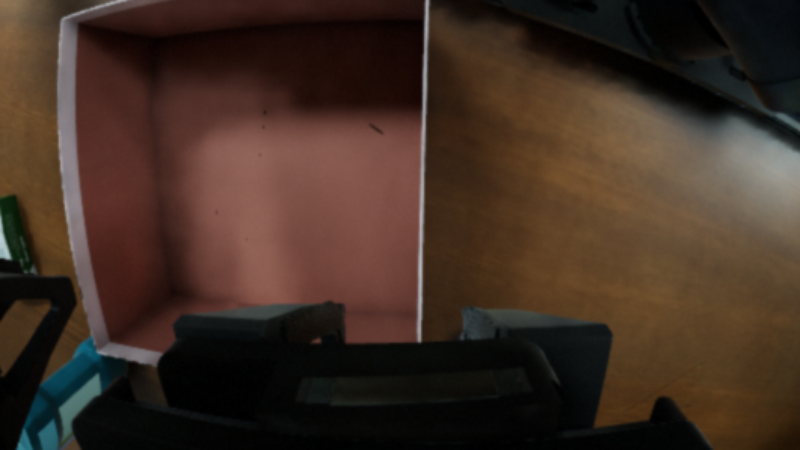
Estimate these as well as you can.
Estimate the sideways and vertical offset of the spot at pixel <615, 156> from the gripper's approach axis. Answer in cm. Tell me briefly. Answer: You'd move 12.8 centimetres right and 4.1 centimetres up.
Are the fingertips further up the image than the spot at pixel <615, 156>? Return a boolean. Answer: False.
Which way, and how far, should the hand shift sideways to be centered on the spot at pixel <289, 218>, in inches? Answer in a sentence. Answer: The horizontal offset in the image from the tool tip to the spot at pixel <289, 218> is 3.1 inches left.
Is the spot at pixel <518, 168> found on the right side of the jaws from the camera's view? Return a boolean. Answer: true
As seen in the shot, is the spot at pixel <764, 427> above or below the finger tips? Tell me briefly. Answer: The spot at pixel <764, 427> appears below the finger tips in the shot.
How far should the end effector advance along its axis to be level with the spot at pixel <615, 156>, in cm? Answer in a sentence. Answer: Measured along the approach axis, the fingertips are short of the spot at pixel <615, 156> by 12.3 centimetres.
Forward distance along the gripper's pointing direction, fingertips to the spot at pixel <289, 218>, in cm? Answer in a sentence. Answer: The remaining forward travel before the fingers are even with the spot at pixel <289, 218> is 12.2 centimetres.
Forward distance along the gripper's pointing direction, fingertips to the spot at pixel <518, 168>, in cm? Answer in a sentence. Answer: The approach-axis offset between the TCP and the spot at pixel <518, 168> is 12.4 centimetres.
